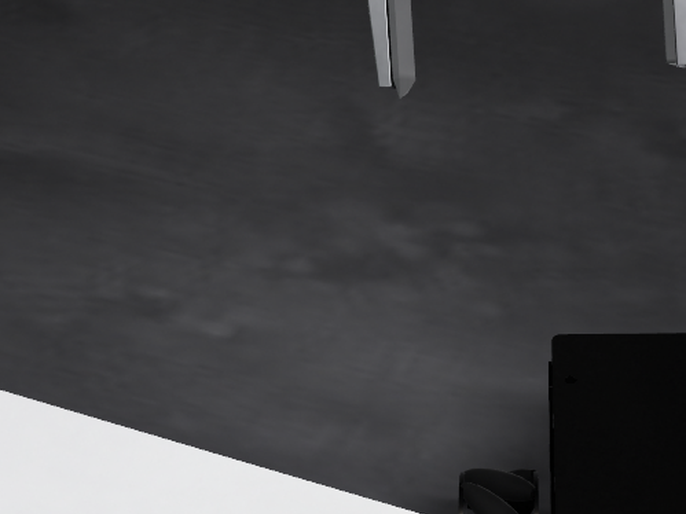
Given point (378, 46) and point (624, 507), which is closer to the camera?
point (378, 46)

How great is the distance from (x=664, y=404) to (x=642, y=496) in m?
0.110

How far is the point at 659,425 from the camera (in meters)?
1.749

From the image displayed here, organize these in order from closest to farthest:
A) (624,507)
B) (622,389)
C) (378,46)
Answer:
1. (378,46)
2. (624,507)
3. (622,389)

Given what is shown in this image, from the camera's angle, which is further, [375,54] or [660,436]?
[660,436]

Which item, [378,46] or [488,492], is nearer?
[378,46]

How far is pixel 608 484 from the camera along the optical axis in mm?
1700

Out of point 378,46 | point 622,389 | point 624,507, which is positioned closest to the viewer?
point 378,46

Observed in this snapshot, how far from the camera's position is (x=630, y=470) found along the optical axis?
5.611ft

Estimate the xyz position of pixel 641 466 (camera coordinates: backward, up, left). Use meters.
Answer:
(-1.713, -0.169, -0.240)

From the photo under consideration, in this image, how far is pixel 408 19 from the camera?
26.30 inches

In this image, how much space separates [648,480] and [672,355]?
153 mm

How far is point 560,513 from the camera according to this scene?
1.678 metres

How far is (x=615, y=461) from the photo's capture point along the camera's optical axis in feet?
5.643

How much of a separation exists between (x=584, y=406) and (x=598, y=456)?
0.061 meters

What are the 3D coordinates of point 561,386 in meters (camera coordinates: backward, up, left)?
(-1.793, -0.109, -0.184)

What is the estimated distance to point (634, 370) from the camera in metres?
1.804

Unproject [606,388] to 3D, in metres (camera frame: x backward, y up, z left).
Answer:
(-1.788, -0.110, -0.222)

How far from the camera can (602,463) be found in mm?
1718

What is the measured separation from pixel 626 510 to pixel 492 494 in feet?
0.608

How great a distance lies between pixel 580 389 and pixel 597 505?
0.136 m

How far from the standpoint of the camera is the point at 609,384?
179.2 cm

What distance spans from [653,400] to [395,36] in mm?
1164
